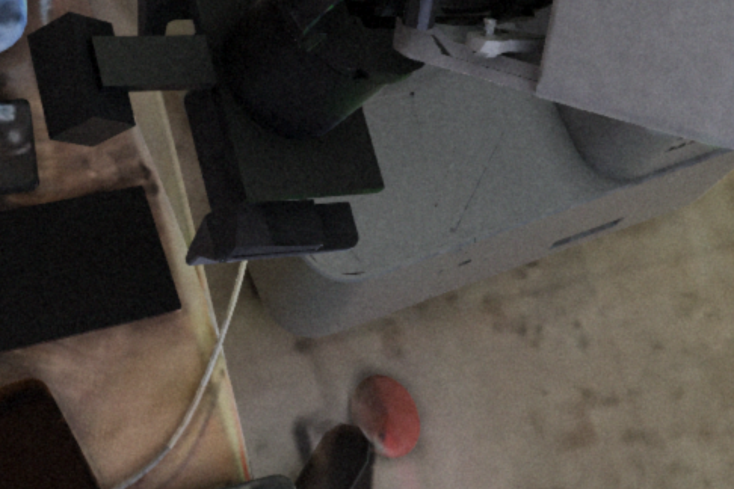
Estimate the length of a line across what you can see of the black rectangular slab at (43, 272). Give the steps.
Real size ≈ 7.1 cm
Edges: (29, 205), (57, 339)
Apparent size = √((57 - 29)² + (339 - 205)²) = 137 px
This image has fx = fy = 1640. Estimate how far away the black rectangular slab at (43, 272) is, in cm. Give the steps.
Distance = focal length · real size / apparent size = 1640 · 7.1 / 137 = 85.0 cm
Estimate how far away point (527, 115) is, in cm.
147.3
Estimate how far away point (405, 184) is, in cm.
143.2
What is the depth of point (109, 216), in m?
0.833
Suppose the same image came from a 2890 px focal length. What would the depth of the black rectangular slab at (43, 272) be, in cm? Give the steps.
Distance = focal length · real size / apparent size = 2890 · 7.1 / 137 = 149.8 cm
